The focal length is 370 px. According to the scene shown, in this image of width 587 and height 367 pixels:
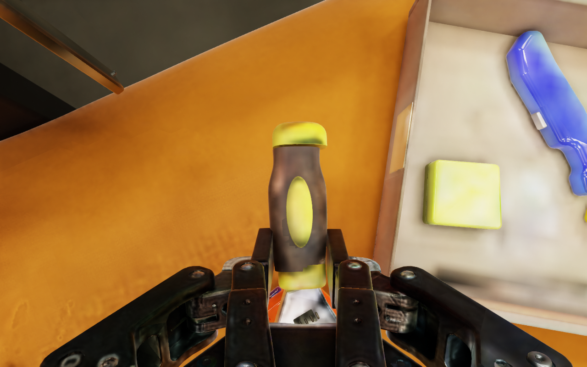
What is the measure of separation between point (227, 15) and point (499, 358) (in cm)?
85.7

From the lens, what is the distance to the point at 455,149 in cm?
31.0

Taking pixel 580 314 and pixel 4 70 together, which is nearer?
pixel 580 314

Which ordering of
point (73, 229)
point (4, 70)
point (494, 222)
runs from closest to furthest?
point (494, 222), point (73, 229), point (4, 70)

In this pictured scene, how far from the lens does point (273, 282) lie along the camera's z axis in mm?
300

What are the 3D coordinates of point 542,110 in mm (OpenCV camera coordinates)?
(203, -59, 298)

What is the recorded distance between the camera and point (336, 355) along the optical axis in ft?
0.29

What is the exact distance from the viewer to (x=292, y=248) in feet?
0.56

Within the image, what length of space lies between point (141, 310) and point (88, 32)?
2.917ft

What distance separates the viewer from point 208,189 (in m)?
0.31

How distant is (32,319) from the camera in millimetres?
294

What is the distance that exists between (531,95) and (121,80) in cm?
76.5

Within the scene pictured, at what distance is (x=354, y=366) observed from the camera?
0.09 m

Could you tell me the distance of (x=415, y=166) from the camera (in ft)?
1.01

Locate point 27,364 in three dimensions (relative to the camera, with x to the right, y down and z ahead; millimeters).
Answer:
(-211, 143, 290)

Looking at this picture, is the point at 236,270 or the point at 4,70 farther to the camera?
the point at 4,70

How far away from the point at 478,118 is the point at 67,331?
383 mm
